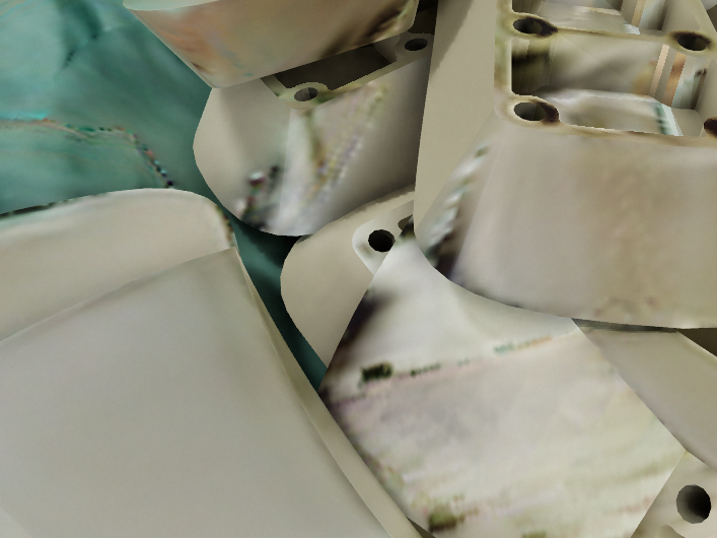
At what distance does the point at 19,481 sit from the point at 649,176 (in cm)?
7.9

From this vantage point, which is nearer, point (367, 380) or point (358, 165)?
point (367, 380)

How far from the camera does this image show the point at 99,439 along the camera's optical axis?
132 mm

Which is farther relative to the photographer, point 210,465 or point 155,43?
point 155,43

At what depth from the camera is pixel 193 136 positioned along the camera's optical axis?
8.11 inches

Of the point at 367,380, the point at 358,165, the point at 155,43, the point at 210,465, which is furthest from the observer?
the point at 155,43

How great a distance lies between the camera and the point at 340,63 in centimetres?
19.3

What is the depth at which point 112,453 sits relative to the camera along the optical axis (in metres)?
0.131

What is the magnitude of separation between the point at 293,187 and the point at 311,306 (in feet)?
0.065

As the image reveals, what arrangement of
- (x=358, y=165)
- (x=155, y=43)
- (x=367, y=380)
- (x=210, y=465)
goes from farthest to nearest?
1. (x=155, y=43)
2. (x=358, y=165)
3. (x=367, y=380)
4. (x=210, y=465)

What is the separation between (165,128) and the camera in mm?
205

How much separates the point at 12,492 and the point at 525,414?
2.33 inches

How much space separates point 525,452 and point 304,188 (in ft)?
0.192

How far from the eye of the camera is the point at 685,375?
12.6 cm

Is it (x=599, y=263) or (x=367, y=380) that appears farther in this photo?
(x=367, y=380)

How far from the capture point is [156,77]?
211 mm

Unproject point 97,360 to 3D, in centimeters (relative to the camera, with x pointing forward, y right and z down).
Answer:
(13.8, -3.1, 1.1)

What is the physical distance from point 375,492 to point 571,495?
23mm

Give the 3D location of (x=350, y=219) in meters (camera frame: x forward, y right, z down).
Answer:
(0.168, -0.001, -0.007)

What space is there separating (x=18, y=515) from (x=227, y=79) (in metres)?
0.071

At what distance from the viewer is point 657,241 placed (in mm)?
130

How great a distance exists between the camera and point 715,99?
14.4 cm

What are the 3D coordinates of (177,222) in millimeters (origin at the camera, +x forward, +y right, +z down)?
(172, -27, -7)
